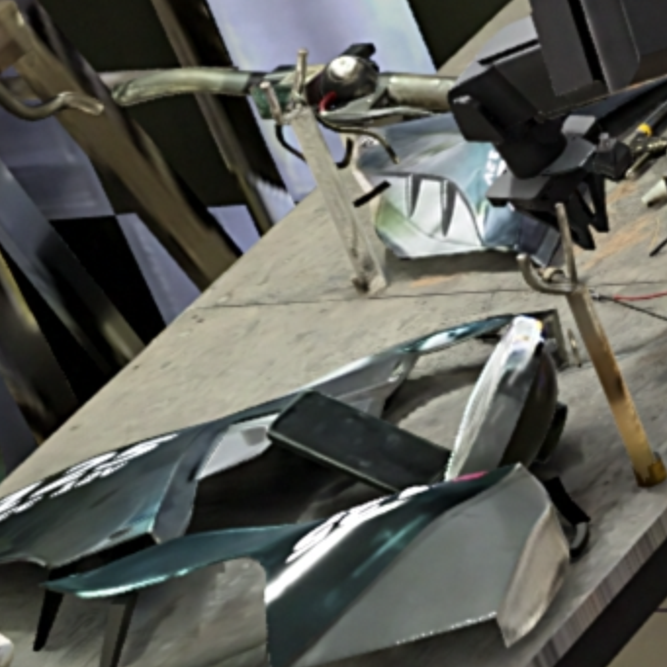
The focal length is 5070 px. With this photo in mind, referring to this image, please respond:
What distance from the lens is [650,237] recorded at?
4.637m

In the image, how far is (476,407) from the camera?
4.219 meters

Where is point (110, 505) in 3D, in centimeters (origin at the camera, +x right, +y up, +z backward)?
(-19.2, -14.8, -436.6)

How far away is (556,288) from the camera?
160.93 inches

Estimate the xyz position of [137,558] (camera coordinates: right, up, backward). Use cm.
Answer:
(-16.1, -18.6, -419.2)

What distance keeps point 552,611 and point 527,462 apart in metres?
0.214

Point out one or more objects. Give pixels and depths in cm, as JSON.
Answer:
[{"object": "dark side panel", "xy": [505, 534], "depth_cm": 405.8}]

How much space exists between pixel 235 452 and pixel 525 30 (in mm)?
460

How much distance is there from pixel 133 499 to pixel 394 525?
0.356 meters

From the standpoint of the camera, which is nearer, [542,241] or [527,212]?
[527,212]

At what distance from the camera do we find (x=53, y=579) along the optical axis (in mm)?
4329

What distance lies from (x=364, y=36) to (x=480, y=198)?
4.661 feet

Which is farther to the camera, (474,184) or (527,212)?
(474,184)

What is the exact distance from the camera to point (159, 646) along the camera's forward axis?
4.259 metres

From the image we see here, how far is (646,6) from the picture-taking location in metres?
3.998

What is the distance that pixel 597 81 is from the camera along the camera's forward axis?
13.399ft

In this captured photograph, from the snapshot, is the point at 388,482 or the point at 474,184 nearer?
the point at 388,482

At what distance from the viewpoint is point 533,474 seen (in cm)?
428.6
